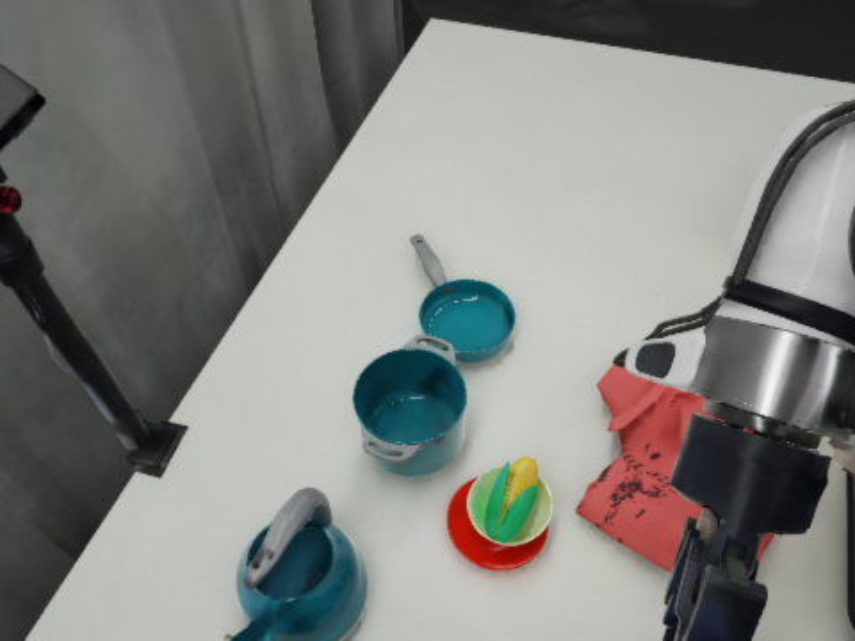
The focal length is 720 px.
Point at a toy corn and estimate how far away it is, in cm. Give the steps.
Pixel: (510, 519)
Endpoints: (491, 539), (532, 457)
Apparent size = sqrt((532 - 491)**2 + (539 - 457)**2) = 92 px
Physical size ~ 8.5 cm
Depth = focal length * physical size / apparent size = 720 * 8.5 / 92 = 66.5 cm
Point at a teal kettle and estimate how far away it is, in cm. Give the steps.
Pixel: (305, 581)
Endpoints: (238, 564), (365, 564)
Apparent size = 365 - 238 = 127 px
Physical size ~ 11.4 cm
Depth = focal length * physical size / apparent size = 720 * 11.4 / 127 = 64.6 cm
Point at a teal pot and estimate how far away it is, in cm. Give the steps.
Pixel: (410, 396)
Endpoints: (399, 349), (426, 475)
Apparent size = sqrt((426 - 399)**2 + (475 - 349)**2) = 129 px
Physical size ~ 13.2 cm
Depth = focal length * physical size / apparent size = 720 * 13.2 / 129 = 73.7 cm
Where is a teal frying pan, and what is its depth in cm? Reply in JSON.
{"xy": [465, 312], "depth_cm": 88.1}
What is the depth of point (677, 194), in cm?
100.7
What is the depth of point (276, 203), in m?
1.14
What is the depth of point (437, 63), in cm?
123.1
